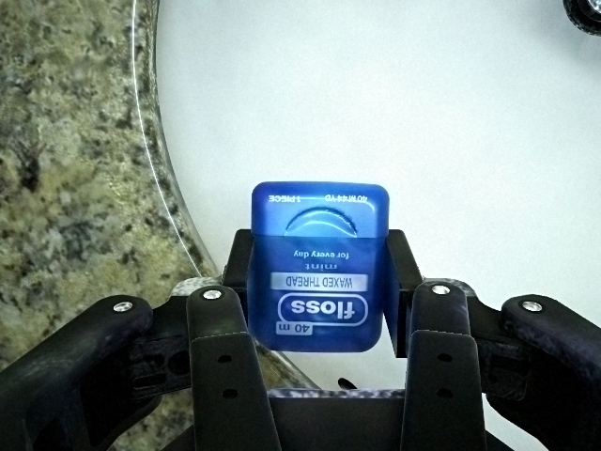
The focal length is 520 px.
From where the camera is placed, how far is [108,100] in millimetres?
238

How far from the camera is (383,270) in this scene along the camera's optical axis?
0.153 m

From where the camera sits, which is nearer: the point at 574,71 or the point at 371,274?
the point at 371,274

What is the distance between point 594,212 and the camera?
36.7cm

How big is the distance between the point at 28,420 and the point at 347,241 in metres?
0.091

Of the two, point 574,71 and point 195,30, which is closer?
point 195,30

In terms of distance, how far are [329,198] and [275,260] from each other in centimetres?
2.3

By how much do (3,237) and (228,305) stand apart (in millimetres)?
186

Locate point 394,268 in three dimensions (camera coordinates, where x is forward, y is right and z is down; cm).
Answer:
(13.5, 2.4, 1.1)

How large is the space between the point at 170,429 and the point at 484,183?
10.25 inches

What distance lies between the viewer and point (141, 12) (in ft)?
0.767

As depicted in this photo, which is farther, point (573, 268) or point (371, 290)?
point (573, 268)

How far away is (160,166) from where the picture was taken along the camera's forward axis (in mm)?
243

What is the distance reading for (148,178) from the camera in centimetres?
24.1

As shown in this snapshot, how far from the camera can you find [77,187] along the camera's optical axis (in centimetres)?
24.4

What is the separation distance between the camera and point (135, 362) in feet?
0.368

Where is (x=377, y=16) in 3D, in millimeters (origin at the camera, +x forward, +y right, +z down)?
(357, 53, -142)
